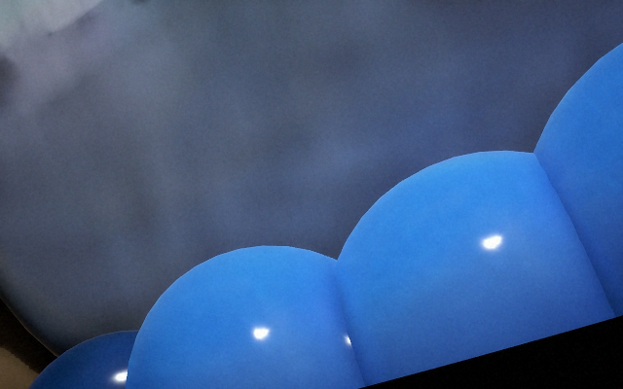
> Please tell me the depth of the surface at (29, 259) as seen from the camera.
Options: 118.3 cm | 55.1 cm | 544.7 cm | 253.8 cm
55.1 cm
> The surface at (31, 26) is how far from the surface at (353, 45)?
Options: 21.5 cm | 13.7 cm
13.7 cm
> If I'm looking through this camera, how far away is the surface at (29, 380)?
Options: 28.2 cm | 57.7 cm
57.7 cm
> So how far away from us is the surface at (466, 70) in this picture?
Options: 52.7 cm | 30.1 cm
52.7 cm
